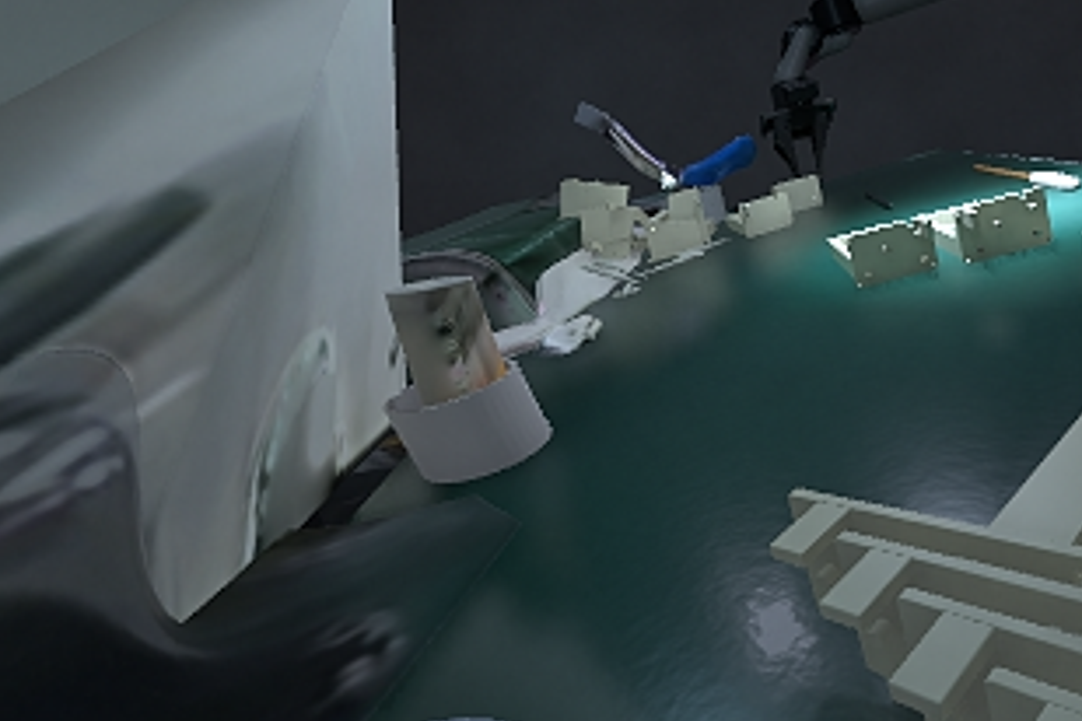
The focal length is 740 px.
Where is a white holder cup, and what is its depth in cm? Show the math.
Pixel: (491, 425)
Opposite edges: (410, 451), (528, 392)
Size in the image = √((528 − 410)² + (451 − 392)²) = 132 px
True size ≈ 7.7 cm
Distance = focal length × true size ÷ size in the image = 740 × 7.7 ÷ 132 = 43.2 cm
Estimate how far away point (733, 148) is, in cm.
107.9
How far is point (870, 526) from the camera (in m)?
0.185
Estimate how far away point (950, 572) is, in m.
0.155
